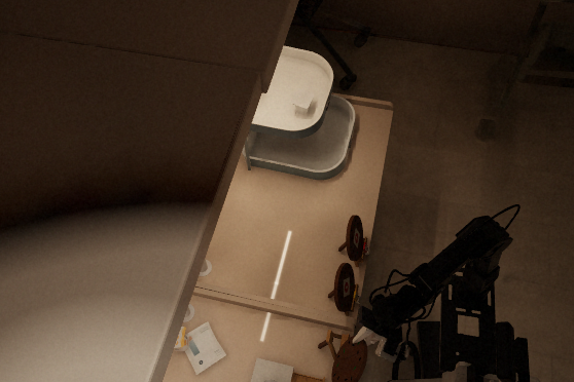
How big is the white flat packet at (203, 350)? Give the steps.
True span ≈ 11.8 cm
Opposite edges: (192, 330), (211, 365)
Apparent span = sqrt((211 - 192)^2 + (365 - 330)^2) = 40 px
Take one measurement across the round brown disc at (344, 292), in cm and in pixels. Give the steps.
True span ≈ 13.7 cm
Opposite edges: (344, 262), (344, 311)
Apparent span = 311 - 262 = 49 px
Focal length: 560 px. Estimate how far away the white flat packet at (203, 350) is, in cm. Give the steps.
Depth = focal length * true span / apparent span = 560 * 11.8 / 40 = 165.2 cm
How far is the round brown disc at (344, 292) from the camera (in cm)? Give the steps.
Depth = focal length * true span / apparent span = 560 * 13.7 / 49 = 156.6 cm
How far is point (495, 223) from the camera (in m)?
1.272
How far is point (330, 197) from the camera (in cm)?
186.6
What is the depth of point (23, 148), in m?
0.761
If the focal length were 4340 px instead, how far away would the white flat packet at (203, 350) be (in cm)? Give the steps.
Depth = focal length * true span / apparent span = 4340 * 11.8 / 40 = 1280.3 cm
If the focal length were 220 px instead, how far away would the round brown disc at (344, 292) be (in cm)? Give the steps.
Depth = focal length * true span / apparent span = 220 * 13.7 / 49 = 61.5 cm
